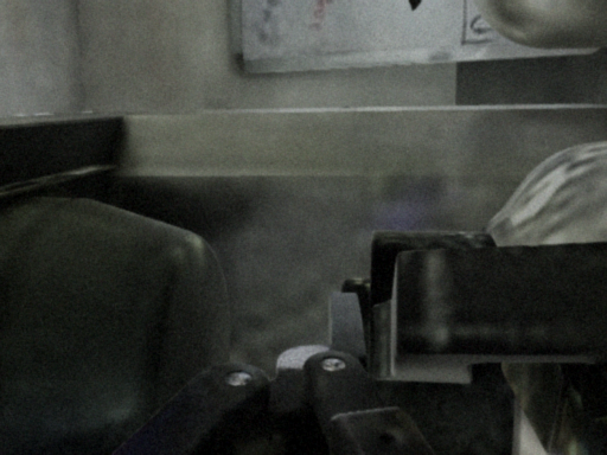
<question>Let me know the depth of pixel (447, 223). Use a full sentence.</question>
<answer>The distance between the lens and pixel (447, 223) is 13.7 inches.</answer>
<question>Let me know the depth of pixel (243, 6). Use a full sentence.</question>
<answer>The distance between the lens and pixel (243, 6) is 25.0 inches.</answer>
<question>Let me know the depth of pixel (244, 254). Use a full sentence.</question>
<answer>The distance between the lens and pixel (244, 254) is 14.4 inches.</answer>
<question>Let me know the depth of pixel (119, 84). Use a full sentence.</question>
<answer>The distance between the lens and pixel (119, 84) is 26.8 inches.</answer>
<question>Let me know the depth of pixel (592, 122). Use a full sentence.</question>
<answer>The distance between the lens and pixel (592, 122) is 13.9 inches.</answer>
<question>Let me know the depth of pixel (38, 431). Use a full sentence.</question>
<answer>The distance between the lens and pixel (38, 431) is 7.9 inches.</answer>
